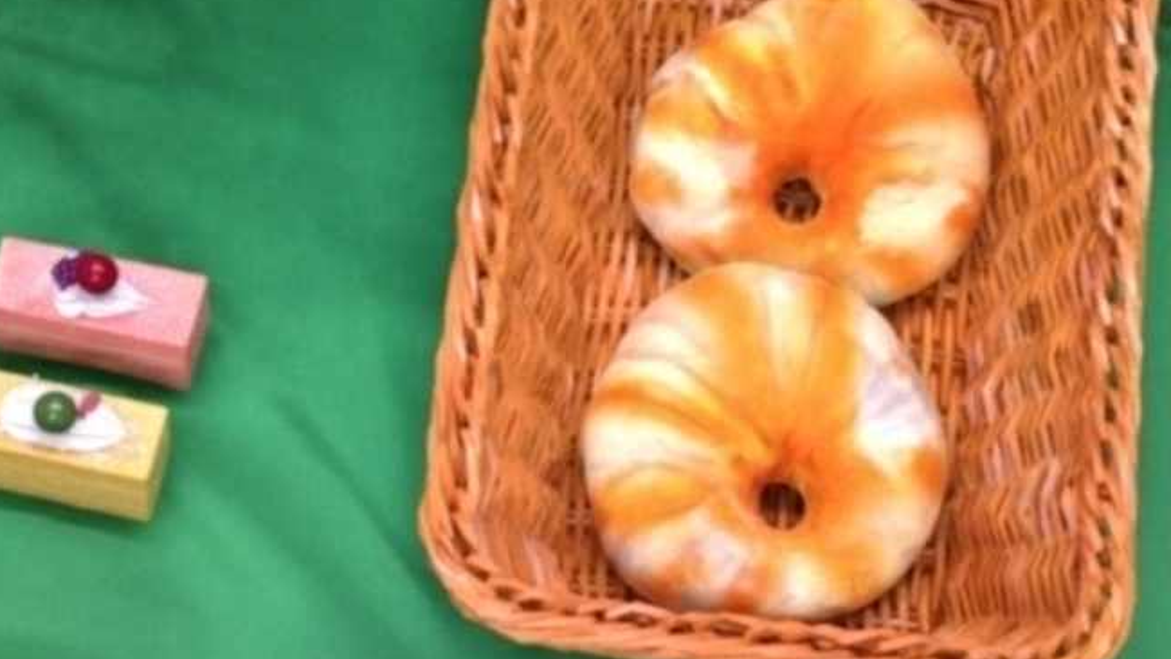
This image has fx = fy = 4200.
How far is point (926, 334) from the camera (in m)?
1.29
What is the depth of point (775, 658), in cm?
116.1
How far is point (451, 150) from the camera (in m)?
1.33
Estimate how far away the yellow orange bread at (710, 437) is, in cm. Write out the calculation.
Real span ≈ 10.9 cm
Edges: (583, 426), (947, 459)
Apparent span = √((947 - 583)² + (459 - 426)²) = 365 px
Depth = focal length · real span / apparent span = 4200 · 10.9 / 365 = 125.4 cm
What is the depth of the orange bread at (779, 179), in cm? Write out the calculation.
Real span ≈ 10.7 cm
Edges: (661, 245), (965, 77)
Apparent span = √((965 - 661)² + (245 - 77)²) = 347 px
Depth = focal length · real span / apparent span = 4200 · 10.7 / 347 = 129.5 cm
